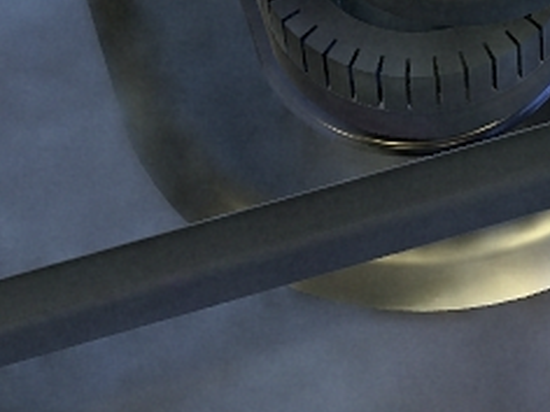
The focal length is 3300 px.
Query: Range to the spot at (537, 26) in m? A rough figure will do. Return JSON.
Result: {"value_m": 0.45}
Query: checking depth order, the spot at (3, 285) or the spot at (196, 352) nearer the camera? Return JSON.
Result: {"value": "spot at (3, 285)"}
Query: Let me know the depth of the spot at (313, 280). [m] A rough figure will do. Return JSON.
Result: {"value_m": 0.46}
